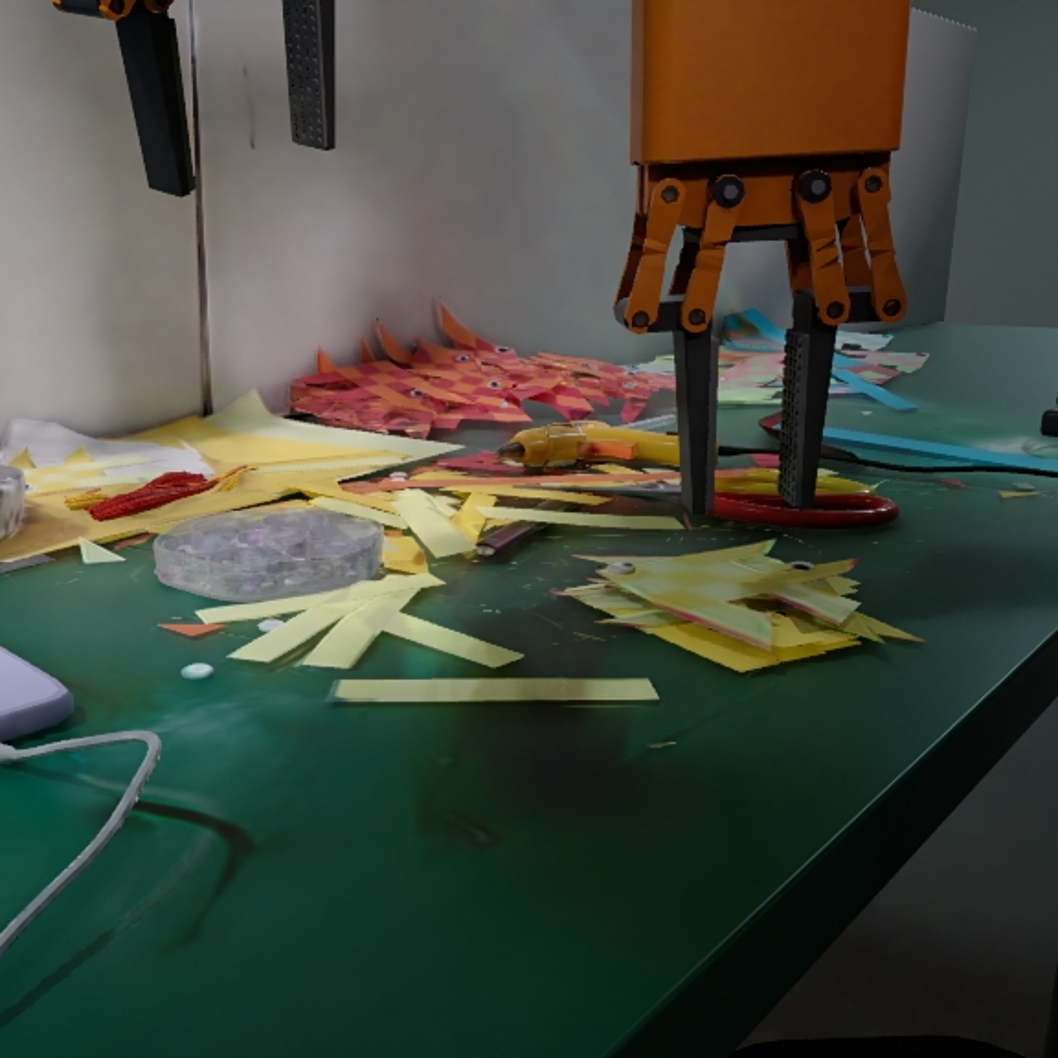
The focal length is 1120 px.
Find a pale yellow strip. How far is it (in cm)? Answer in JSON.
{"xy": [355, 689], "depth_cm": 36.9}
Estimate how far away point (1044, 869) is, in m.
1.614
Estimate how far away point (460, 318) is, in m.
1.049
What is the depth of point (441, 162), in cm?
99.9
